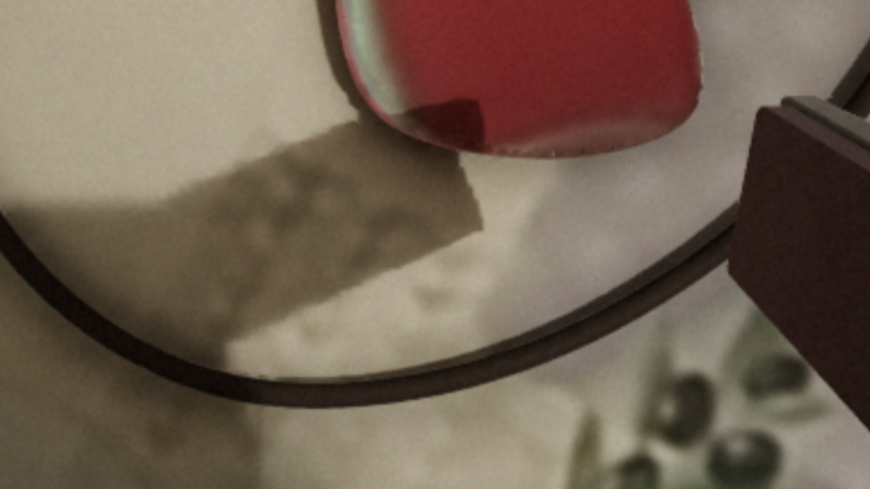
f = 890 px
**What is the distance between the camera and the spot at (508, 142)? A rough figure will do. Tell me briefly.**
Depth: 5 inches.

**Operator question: is the spot at (508, 142) on the right of the gripper? Yes or no?**
yes

